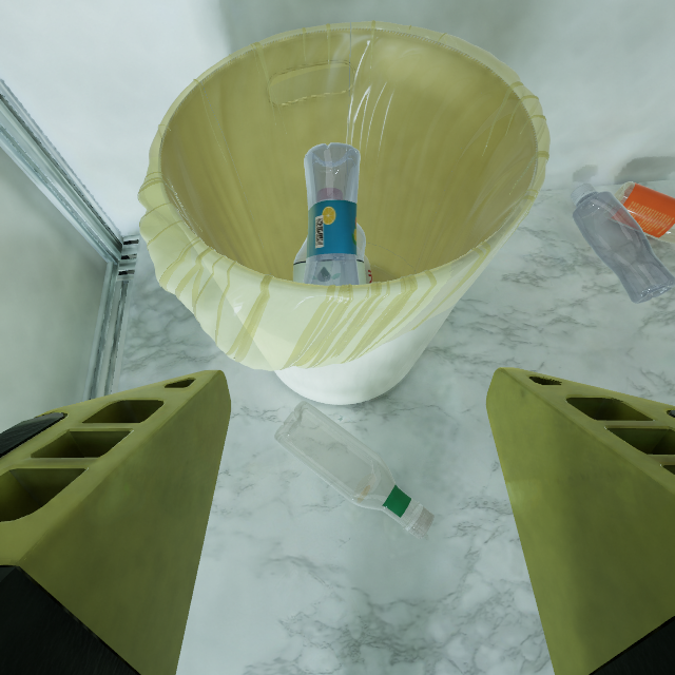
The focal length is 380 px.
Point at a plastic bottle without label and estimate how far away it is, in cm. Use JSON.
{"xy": [647, 280], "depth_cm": 50.3}
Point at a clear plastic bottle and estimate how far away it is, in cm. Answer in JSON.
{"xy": [370, 480], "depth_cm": 39.1}
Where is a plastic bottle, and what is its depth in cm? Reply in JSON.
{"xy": [330, 188], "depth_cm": 32.8}
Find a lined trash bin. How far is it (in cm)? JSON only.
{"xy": [416, 81], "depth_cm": 33.0}
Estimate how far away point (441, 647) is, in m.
0.376
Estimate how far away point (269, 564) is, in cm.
40.7
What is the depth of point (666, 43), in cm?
44.5
